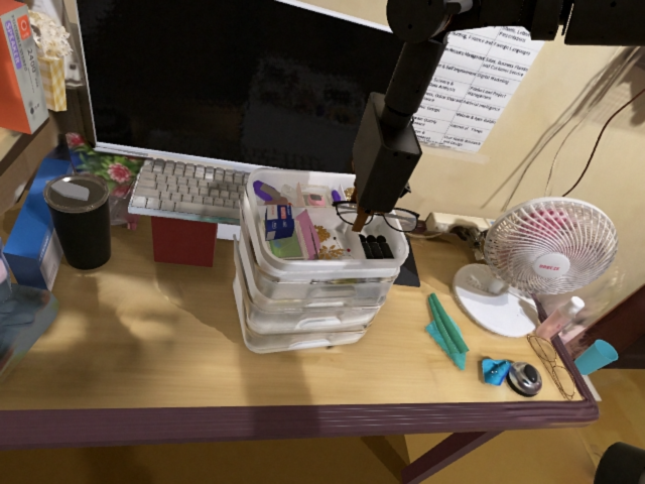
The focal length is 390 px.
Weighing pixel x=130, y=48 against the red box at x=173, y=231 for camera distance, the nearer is pixel x=130, y=48.
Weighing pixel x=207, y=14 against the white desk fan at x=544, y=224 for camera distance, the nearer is pixel x=207, y=14.
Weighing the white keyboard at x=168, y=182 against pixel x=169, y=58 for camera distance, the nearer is pixel x=169, y=58.
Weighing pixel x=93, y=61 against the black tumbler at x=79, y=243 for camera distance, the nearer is pixel x=93, y=61.
